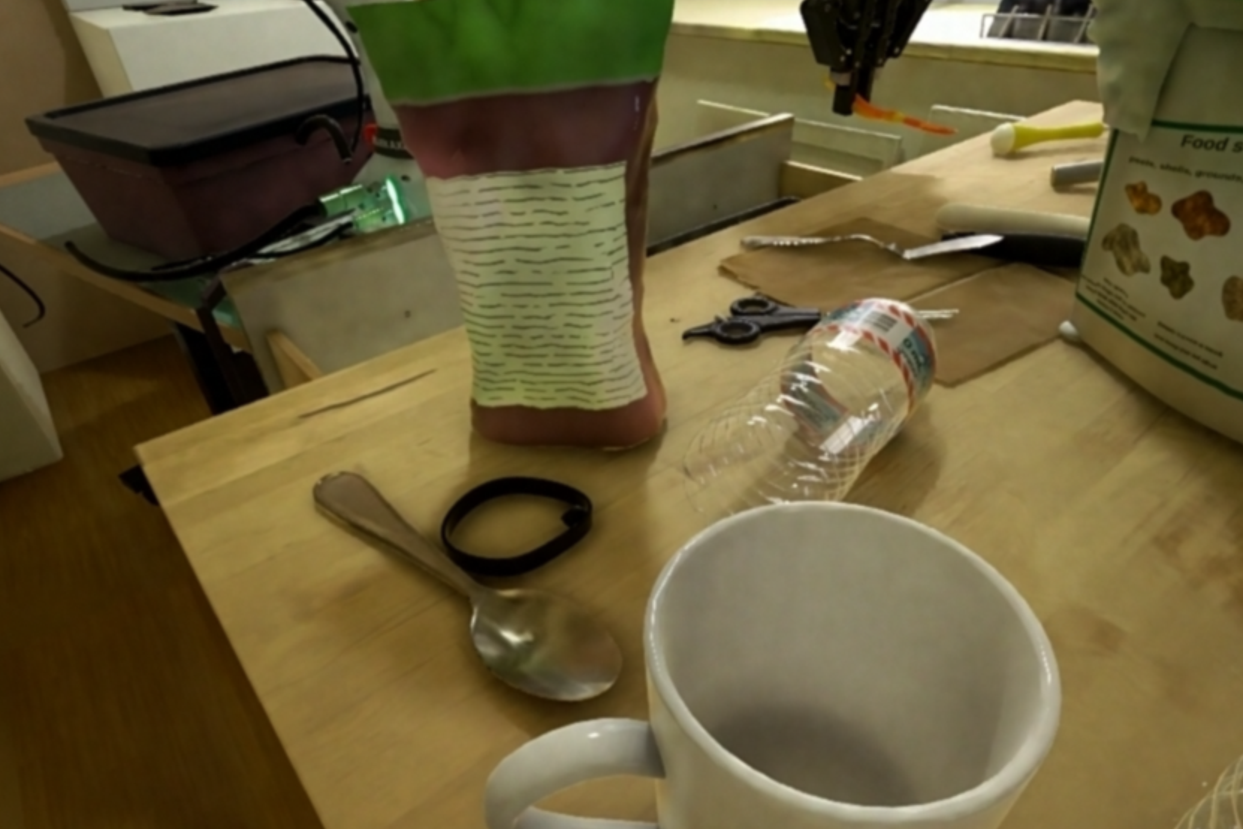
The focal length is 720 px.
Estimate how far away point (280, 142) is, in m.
0.954
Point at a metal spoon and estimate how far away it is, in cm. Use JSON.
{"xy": [587, 663], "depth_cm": 25.5}
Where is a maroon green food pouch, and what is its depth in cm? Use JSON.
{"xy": [557, 355], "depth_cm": 33.3}
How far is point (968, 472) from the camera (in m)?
0.340
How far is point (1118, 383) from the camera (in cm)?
39.3
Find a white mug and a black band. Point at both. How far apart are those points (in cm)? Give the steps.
White mug: pixel (793, 807), depth ≈ 12.2 cm
Black band: pixel (581, 514), depth ≈ 31.5 cm
Gap in the image plane ≈ 5.7 cm
Depth gap = 31.5 − 12.2 = 19.3 cm
Total distance = √(gap in the image plane² + depth gap²) = √(5.7² + 19.3²) = 20.1 cm
